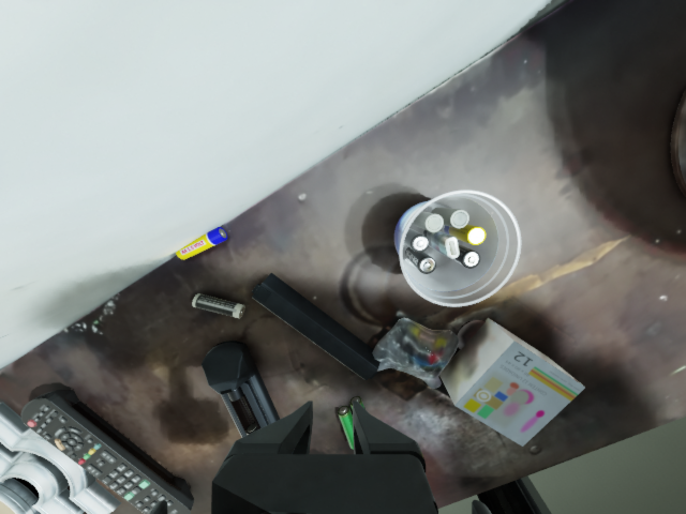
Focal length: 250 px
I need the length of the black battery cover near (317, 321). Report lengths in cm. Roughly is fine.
15 centimetres
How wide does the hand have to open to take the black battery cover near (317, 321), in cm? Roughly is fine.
3 centimetres
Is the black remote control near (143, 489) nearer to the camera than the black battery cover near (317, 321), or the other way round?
The black battery cover
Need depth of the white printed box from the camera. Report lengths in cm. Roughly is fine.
23 centimetres
